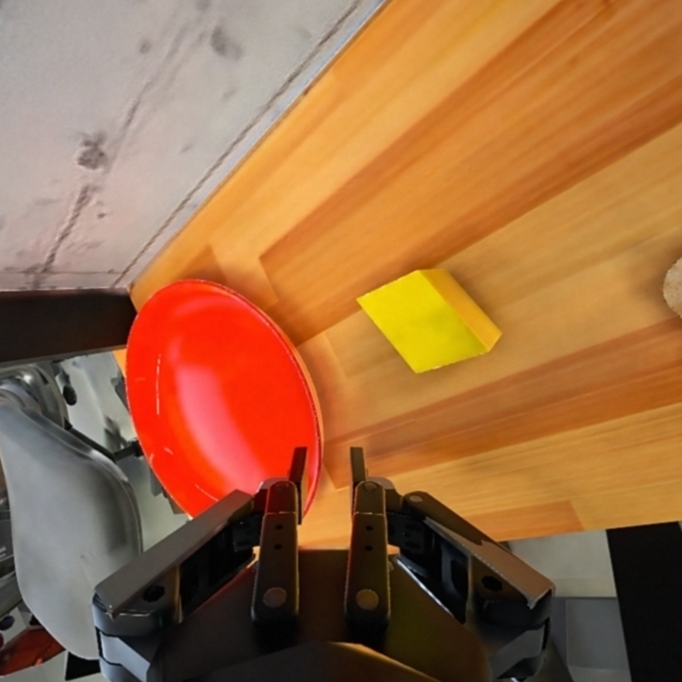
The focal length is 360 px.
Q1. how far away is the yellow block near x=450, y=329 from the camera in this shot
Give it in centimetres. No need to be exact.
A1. about 13 centimetres

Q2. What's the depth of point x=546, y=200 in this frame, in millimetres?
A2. about 146 millimetres

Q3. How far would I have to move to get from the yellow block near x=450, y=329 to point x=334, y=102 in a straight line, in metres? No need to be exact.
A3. about 0.13 metres

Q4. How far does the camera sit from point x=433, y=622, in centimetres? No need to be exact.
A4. about 9 centimetres

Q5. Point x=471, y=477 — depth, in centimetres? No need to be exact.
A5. about 18 centimetres

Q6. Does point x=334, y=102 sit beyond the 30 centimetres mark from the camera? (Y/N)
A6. N

